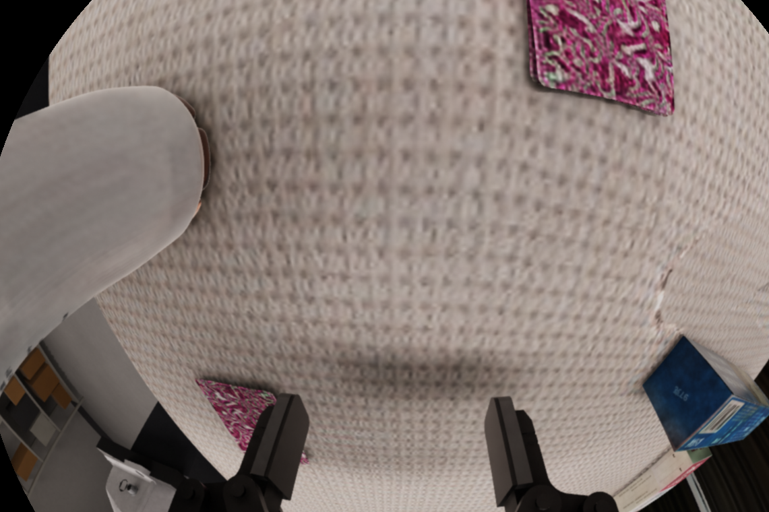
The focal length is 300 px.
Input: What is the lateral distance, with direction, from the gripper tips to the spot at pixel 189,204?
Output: Left 6.3 centimeters
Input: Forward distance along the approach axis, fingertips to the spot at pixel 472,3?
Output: 2.5 centimeters
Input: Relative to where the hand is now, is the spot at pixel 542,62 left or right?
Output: Right
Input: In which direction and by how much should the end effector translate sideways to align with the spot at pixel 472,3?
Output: Right 2.5 centimeters
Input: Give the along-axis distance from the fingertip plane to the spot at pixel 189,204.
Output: 0.6 centimeters
